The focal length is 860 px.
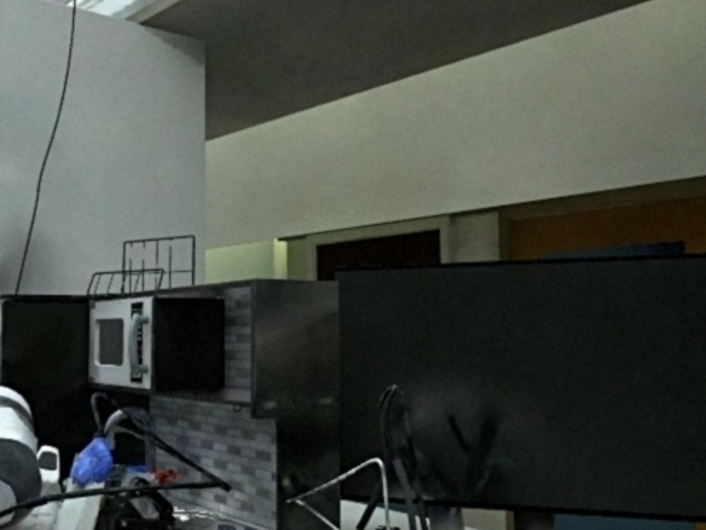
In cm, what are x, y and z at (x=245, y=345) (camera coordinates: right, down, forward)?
(-17.4, 13.0, 139.6)

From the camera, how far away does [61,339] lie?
5.162 ft

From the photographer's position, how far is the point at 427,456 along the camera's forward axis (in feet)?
4.411

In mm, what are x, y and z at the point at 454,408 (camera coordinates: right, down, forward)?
(156, 220, 1328)

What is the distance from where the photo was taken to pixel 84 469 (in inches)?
35.99

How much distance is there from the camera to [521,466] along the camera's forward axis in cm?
129.4

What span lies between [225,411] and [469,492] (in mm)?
419

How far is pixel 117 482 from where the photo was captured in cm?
120.5

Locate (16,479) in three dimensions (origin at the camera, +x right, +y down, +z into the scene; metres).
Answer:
(-0.318, 0.202, 0.816)

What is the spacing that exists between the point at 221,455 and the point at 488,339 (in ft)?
1.613

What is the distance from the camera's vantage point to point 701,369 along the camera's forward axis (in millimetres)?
1204

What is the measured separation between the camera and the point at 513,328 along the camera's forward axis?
4.248 feet

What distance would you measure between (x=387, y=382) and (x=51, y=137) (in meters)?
1.363

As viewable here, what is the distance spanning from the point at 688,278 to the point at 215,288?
665mm

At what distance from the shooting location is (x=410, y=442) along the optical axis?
3.552 ft

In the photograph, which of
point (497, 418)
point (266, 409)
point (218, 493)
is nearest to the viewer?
point (266, 409)

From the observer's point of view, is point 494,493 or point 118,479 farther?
point 494,493

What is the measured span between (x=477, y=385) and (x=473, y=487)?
0.157 m

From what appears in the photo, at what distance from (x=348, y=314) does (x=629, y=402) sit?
447mm

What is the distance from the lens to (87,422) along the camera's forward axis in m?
1.594

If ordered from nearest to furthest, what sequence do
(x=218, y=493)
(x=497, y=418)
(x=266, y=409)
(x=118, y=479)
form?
1. (x=266, y=409)
2. (x=118, y=479)
3. (x=497, y=418)
4. (x=218, y=493)

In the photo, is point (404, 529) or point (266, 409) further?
point (404, 529)
